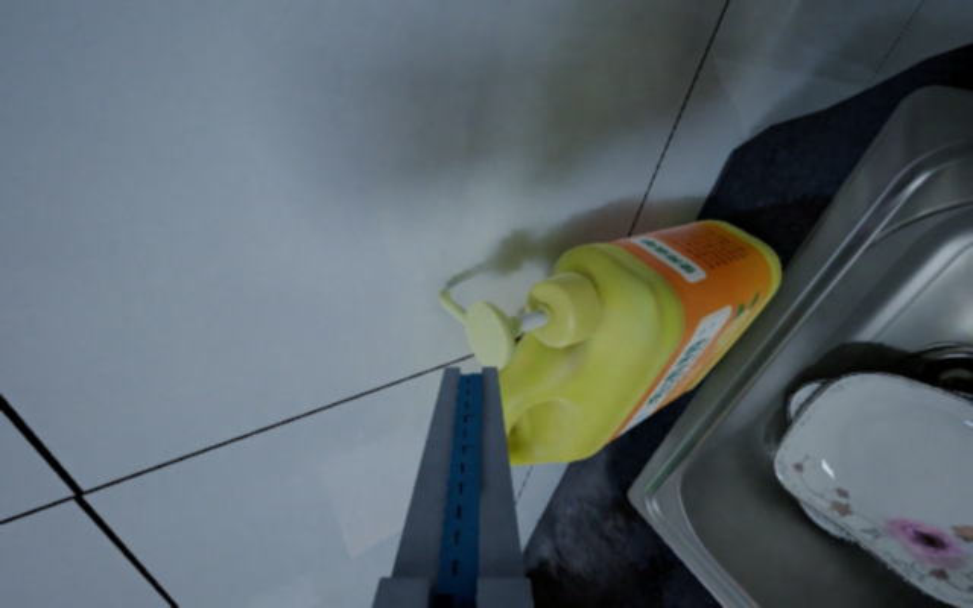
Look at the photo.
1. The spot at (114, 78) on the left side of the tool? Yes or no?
Yes
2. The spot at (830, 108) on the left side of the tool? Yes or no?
No
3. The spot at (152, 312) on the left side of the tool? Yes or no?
Yes
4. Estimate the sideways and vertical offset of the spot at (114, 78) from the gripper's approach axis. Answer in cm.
Left: 8.5 centimetres, then up: 7.0 centimetres
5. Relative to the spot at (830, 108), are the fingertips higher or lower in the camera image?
Lower
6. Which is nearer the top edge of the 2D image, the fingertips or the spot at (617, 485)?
The fingertips
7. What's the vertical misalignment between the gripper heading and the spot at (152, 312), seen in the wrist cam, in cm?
Up: 0.5 centimetres
